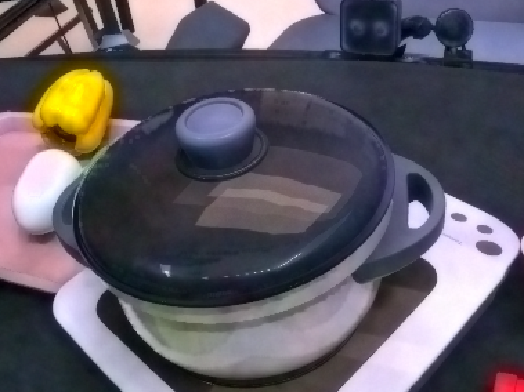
The overall length of the dark pot lid at pixel (195, 203) works out to 4.4 in.
